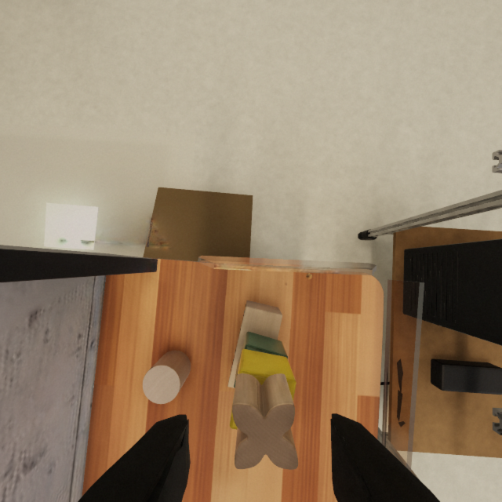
Tell me the distance from the camera to the wooden cylinder.
Answer:
17.0 cm.
The wooden cylinder is on the left or the right of the end effector?
Answer:
Left.
The wooden block at pixel (264, 405): how far in front of the fingers, along the direction the hand points?
Answer:
0.8 cm.
Please report the up or down distance, in the wrist camera image, between the gripper's pointing line and the wooden arch block at pixel (263, 316).
Answer:
Up: 2.8 cm.
how much further does the gripper need to advance to be level with the green block at pixel (261, 341)
Answer:
7.1 cm.
Up-down offset from the TCP line to the wooden block at pixel (264, 405), per the wrist camera?
Answer:
Up: 0.9 cm.
How far laterally do the gripper fingers have to travel to be aligned with the wooden arch block at pixel (263, 316)?
Answer:
Right: 0.7 cm.
How far forward must the end effector still travel before its fingertips come level with the wooden arch block at pixel (263, 316)?
Answer:
8.6 cm.
